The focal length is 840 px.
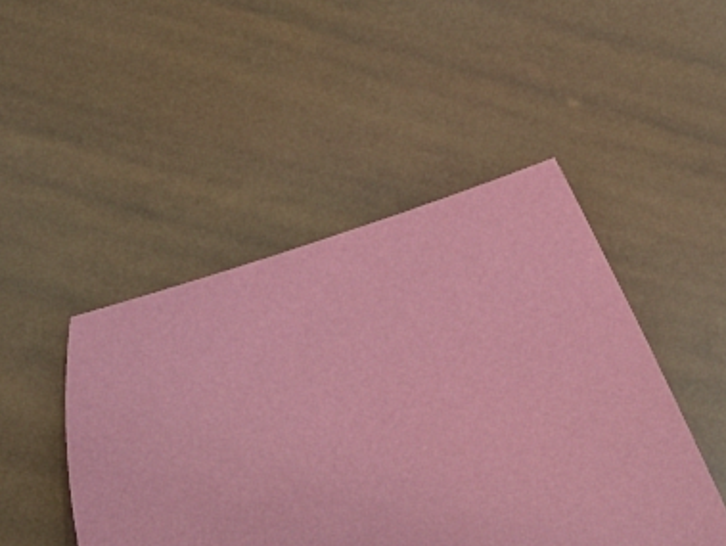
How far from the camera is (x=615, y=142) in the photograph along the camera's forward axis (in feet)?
0.45

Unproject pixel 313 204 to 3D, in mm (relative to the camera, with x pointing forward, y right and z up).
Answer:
(132, -8, 11)

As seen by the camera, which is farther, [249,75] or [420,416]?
[249,75]

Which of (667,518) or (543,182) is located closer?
(667,518)

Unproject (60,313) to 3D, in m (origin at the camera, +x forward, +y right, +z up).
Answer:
(0.125, -0.044, -0.006)

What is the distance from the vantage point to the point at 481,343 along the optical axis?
117 mm

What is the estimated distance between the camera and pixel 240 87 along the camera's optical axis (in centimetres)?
14.3

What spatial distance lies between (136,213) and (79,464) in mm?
40

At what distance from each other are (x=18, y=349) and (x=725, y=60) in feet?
0.41

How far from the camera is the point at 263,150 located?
13.7 centimetres

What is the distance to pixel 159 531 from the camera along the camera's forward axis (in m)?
0.11

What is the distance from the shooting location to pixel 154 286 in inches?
4.99

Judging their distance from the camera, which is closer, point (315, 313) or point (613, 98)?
point (315, 313)

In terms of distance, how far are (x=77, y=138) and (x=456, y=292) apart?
0.222ft

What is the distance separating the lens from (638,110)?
140 millimetres

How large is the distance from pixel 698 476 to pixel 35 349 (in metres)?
0.09

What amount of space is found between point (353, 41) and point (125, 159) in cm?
4.5

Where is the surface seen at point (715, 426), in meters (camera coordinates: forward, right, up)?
(0.115, 0.049, -0.021)

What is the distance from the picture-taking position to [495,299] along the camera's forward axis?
0.394 feet

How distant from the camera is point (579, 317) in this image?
0.392ft

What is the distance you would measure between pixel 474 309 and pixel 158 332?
0.04m
